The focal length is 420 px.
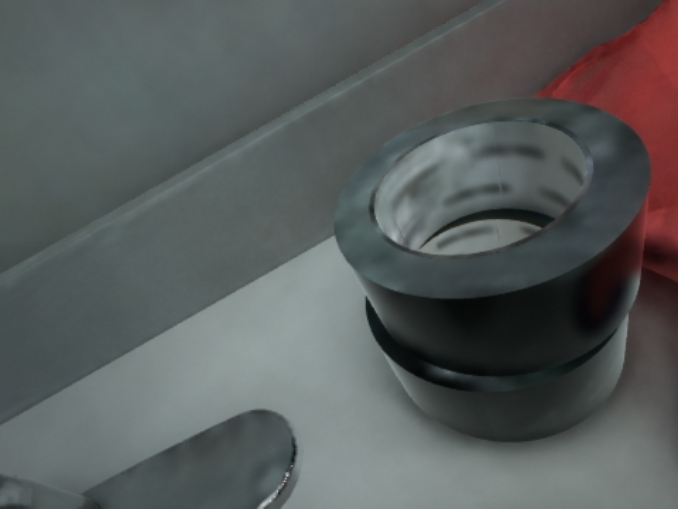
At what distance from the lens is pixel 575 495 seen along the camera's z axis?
0.17 meters

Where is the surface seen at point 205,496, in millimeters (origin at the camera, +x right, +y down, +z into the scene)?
(-67, 121, 210)

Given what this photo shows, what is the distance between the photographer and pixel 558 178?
18.0cm

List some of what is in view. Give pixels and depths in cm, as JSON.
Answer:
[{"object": "black tape roll", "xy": [466, 400], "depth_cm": 16.7}]

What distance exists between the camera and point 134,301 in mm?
310

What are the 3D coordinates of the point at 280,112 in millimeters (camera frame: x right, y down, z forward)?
(-39, -95, 280)

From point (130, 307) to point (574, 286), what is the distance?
0.29 m

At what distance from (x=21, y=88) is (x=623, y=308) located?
30.3 centimetres

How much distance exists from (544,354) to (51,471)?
31.3cm

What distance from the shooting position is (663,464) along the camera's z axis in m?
0.16

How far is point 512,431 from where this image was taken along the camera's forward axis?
17.9 centimetres

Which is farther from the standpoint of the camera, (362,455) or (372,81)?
(372,81)

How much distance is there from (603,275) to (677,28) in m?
0.19

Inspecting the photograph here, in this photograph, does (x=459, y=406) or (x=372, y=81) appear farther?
(x=372, y=81)

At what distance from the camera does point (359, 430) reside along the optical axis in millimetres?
218

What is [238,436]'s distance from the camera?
9.04 inches

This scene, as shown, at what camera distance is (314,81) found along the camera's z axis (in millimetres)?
276

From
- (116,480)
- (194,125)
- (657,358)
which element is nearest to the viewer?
(657,358)
